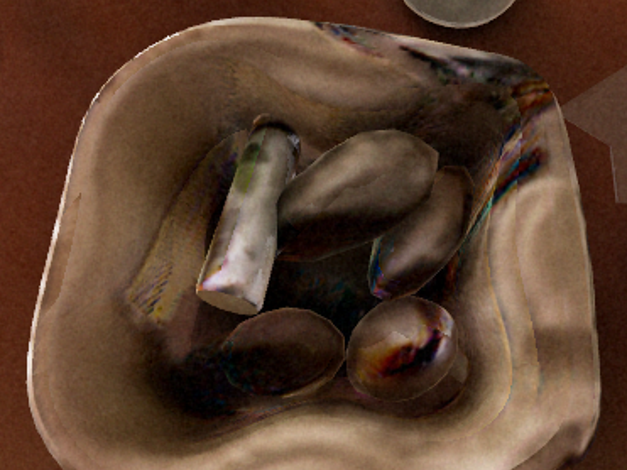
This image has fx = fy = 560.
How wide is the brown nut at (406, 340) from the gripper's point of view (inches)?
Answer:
1.0 inches
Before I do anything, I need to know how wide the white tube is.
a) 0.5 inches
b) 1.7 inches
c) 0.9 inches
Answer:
a
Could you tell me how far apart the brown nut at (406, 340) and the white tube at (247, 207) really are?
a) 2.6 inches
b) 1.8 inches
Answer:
b
